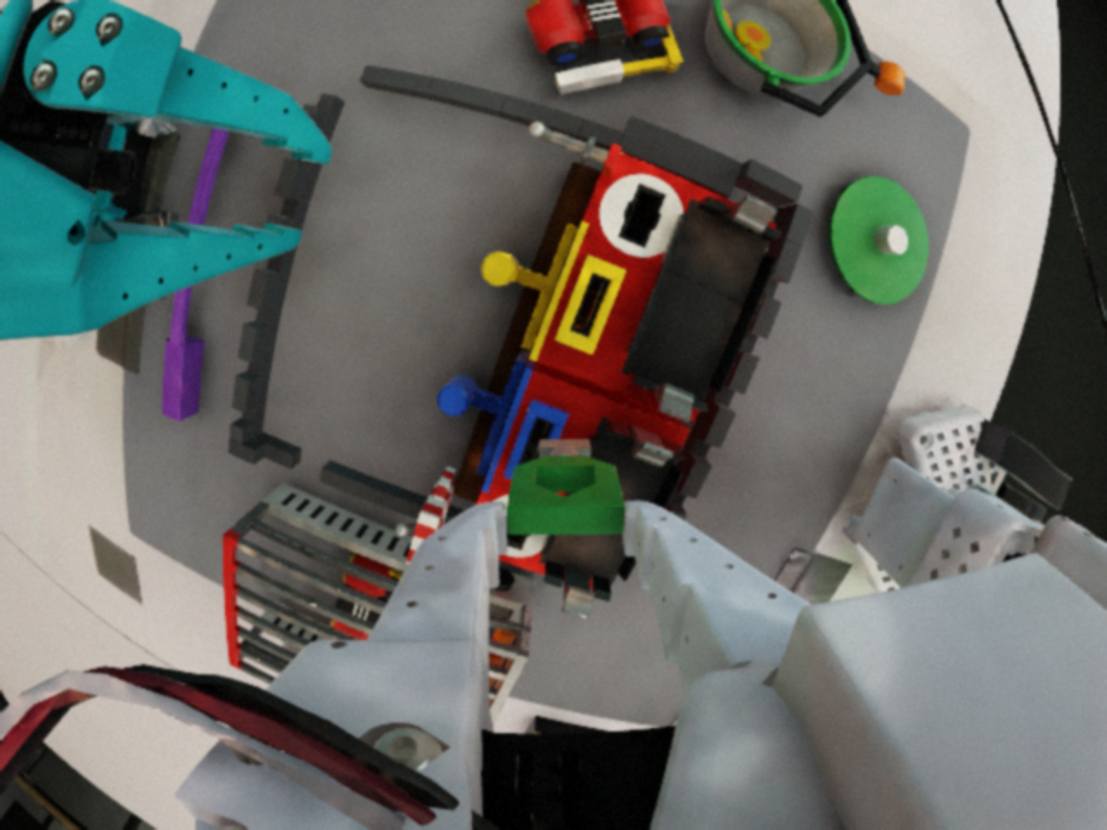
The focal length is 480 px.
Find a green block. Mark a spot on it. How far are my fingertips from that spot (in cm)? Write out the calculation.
Where the fingertips would meet: at (545, 508), depth ≈ 10.4 cm
Green block: at (599, 481), depth ≈ 10.6 cm
Forward = object depth − fingertip depth = 10.6 − 10.4 = 0.2 cm
Right of the fingertips ≈ 1.2 cm
Down from the fingertips ≈ -0.6 cm
Distance = √(forward² + right² + down²) = √(0.2² + 1.2² + (-0.6)²) = 1.4 cm
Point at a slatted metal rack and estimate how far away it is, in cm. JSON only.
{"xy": [305, 509], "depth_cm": 20.5}
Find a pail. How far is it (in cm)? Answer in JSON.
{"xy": [796, 37], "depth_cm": 14.7}
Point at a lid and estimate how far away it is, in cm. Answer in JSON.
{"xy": [877, 239], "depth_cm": 16.6}
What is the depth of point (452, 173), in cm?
17.7
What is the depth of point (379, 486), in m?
0.210
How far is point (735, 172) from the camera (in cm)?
16.5
